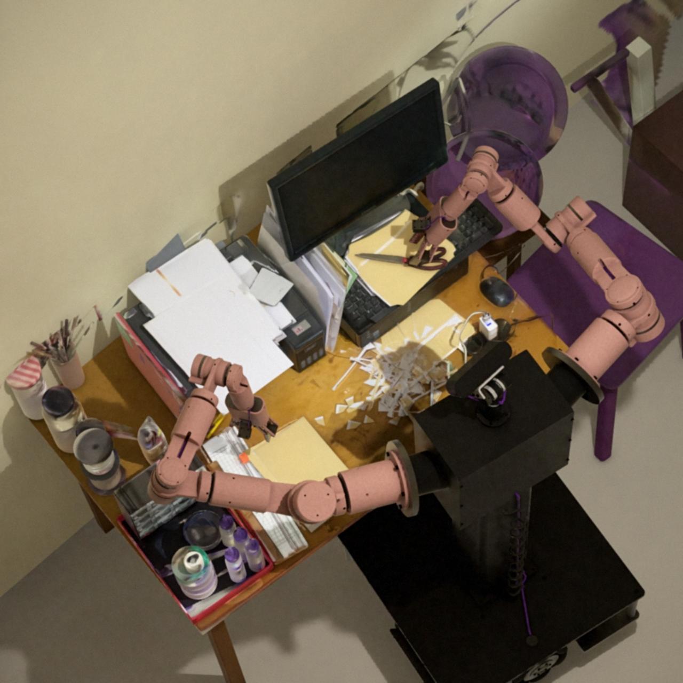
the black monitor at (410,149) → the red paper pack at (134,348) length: 2.6 feet.
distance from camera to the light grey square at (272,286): 14.5 feet.
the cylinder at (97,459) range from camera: 13.9 feet.
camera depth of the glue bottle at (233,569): 13.7 feet.
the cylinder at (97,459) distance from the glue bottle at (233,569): 1.3 feet.
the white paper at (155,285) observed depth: 14.6 feet.
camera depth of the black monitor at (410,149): 14.4 feet.
